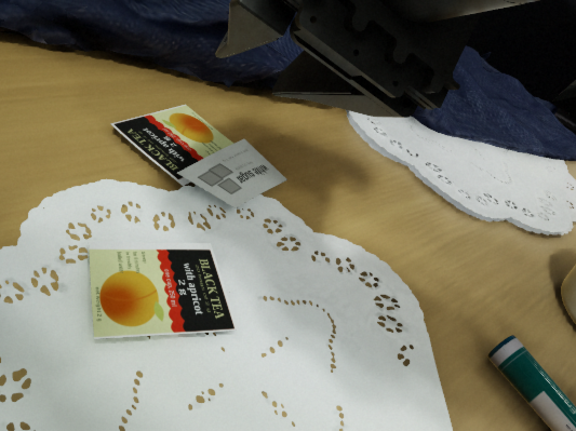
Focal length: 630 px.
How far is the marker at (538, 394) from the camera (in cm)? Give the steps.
Actual size ≈ 1.8 cm
Edges: (529, 403), (554, 382)
Size in pixels = sqrt((554 - 529)^2 + (403 - 382)^2) = 33 px
Distance = focal length * actual size / size in pixels = 630 * 1.8 / 33 = 34.4 cm
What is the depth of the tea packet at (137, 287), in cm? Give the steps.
Actual size ≈ 6.2 cm
Edges: (90, 290), (223, 282)
Size in pixels = sqrt((223 - 90)^2 + (290 - 282)^2) = 133 px
Distance = focal length * actual size / size in pixels = 630 * 6.2 / 133 = 29.4 cm
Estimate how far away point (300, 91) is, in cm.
28.5
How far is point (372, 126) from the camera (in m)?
0.496
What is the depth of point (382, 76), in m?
0.227
